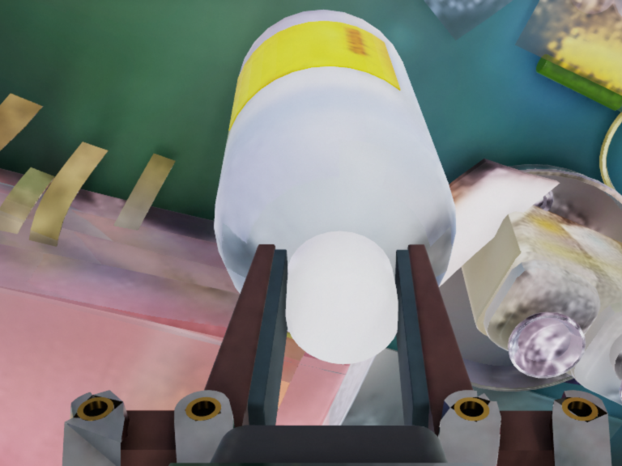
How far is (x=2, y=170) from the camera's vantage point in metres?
0.467

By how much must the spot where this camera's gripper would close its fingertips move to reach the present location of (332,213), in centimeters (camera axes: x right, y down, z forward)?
(-0.2, -1.8, 0.2)

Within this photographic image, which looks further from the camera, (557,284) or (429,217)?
(557,284)

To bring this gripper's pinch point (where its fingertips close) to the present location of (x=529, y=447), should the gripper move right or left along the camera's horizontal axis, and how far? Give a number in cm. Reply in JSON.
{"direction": "right", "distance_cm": 2.9}

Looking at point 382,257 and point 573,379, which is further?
point 573,379

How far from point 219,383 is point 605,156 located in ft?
1.197

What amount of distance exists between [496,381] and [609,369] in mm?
116

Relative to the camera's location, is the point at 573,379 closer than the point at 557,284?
No

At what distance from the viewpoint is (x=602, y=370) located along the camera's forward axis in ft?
1.342

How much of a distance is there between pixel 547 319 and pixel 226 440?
34.1cm

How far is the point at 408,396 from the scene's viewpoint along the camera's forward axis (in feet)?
0.497

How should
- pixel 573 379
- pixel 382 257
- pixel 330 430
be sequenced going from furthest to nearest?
1. pixel 573 379
2. pixel 382 257
3. pixel 330 430

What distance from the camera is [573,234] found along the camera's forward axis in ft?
1.467

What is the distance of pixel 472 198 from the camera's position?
438 mm

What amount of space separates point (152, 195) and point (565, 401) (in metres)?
0.342

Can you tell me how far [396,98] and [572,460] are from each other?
0.455 ft

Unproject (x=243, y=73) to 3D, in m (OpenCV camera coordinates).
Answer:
(-0.025, -0.058, 0.283)

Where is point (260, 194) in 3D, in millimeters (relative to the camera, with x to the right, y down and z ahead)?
(-13, -10, 203)

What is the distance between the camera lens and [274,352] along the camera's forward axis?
161 millimetres

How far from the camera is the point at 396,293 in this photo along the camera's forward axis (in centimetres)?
18.8

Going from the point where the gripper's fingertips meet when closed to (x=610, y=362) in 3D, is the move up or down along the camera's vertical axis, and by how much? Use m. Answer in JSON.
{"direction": "down", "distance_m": 0.057}

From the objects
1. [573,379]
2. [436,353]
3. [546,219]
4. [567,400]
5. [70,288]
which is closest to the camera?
[567,400]

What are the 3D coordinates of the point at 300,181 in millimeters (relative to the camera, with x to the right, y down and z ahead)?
(-3, -13, 198)

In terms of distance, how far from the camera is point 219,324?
1.180ft

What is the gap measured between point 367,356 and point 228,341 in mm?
45

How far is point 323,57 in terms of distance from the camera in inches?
9.71

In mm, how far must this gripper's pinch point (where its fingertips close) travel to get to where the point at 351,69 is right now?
77
